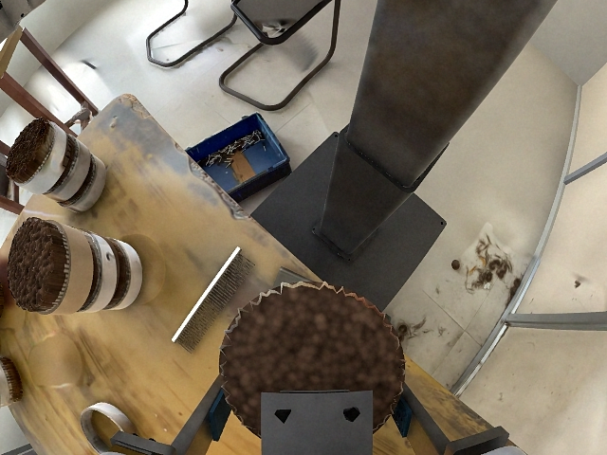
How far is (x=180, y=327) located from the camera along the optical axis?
0.31 meters

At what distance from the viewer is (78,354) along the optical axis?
0.30 m

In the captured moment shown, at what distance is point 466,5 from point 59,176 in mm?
461

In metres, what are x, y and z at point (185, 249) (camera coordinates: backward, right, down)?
(-0.339, -0.153, 0.029)

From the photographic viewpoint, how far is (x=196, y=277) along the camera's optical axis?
0.33 m

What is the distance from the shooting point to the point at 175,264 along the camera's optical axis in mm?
334

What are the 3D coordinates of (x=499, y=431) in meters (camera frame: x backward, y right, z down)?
(-0.068, 0.076, 0.079)

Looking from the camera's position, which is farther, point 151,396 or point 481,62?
point 151,396

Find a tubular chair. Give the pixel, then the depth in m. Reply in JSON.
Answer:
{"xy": [282, 15], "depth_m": 0.963}

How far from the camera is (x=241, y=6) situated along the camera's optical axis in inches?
39.10

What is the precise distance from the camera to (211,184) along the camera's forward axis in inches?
14.20

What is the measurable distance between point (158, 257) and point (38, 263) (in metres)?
0.17

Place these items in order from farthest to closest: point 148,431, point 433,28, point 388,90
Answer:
1. point 148,431
2. point 388,90
3. point 433,28

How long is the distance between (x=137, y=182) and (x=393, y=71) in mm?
371

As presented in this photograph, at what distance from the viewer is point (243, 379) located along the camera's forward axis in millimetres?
113

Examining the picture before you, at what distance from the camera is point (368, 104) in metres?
0.29

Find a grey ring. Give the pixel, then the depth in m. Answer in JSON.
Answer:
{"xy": [86, 417], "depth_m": 0.261}

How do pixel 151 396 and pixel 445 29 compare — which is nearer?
pixel 445 29

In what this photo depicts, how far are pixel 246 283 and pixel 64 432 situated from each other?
459 millimetres
